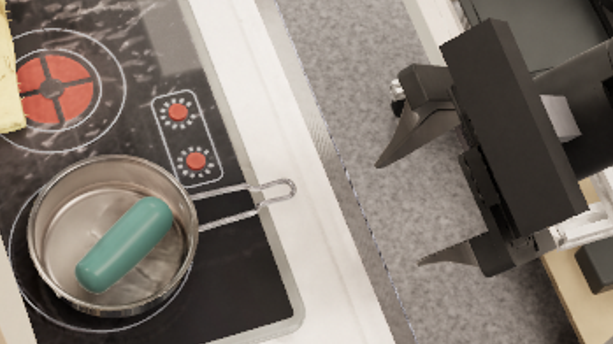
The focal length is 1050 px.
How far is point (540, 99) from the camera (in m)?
0.455
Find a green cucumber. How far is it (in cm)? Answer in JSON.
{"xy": [95, 271], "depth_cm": 58.8}
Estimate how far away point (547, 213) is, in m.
0.438
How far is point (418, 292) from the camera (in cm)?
135.2
